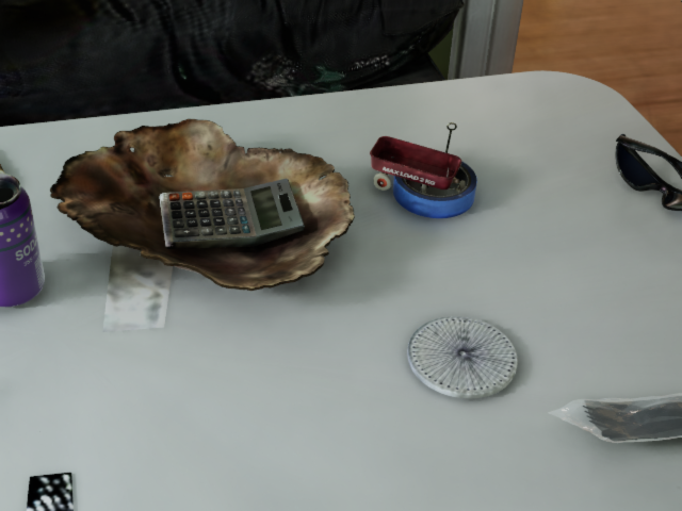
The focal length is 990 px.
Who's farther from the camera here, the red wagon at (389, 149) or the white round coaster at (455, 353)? red wagon
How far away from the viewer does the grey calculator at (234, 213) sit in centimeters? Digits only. 104.2
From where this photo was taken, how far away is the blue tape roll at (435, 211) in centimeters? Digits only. 110.2
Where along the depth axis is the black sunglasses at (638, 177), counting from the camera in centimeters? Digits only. 117.9
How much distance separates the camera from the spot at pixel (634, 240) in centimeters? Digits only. 109.5
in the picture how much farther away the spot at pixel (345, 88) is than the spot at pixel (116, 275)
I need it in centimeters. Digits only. 70.8
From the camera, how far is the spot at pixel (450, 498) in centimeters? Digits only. 81.6
